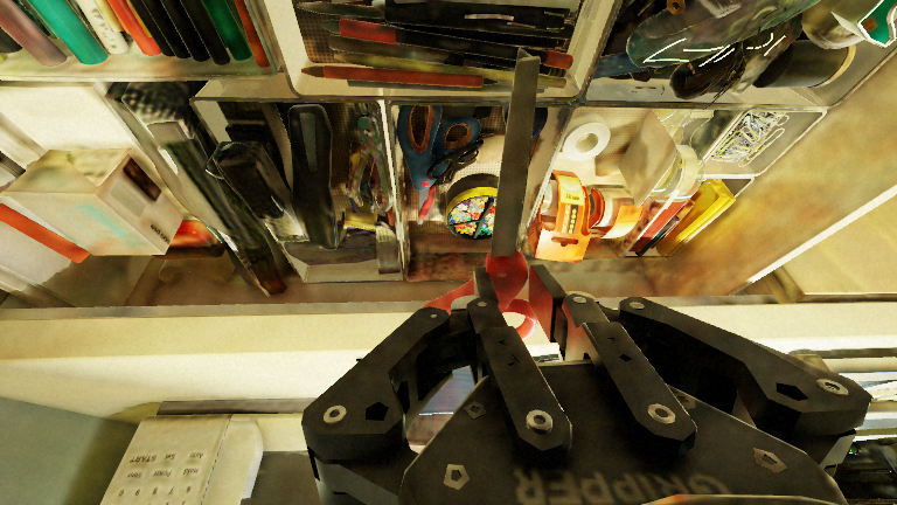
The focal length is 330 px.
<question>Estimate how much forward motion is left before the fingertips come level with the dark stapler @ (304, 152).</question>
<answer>180 mm</answer>
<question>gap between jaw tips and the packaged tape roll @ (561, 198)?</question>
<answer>232 mm</answer>
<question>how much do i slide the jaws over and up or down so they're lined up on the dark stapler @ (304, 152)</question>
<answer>165 mm to the left, 55 mm up</answer>
